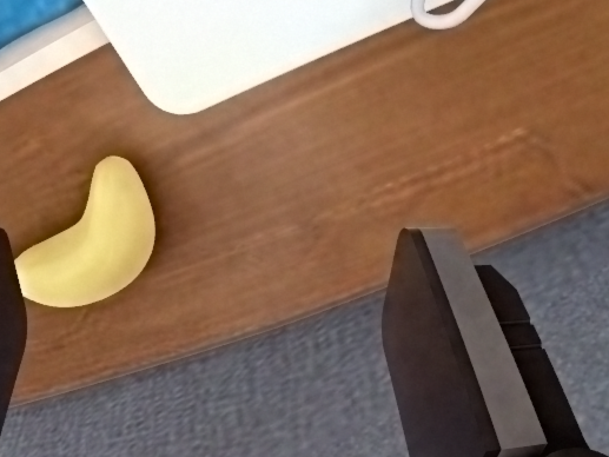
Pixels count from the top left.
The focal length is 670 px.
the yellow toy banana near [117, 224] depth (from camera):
25.2 cm
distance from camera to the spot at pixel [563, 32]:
23.8 cm
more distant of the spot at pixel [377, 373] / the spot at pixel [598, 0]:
The spot at pixel [377, 373]
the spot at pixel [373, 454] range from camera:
26.5 cm
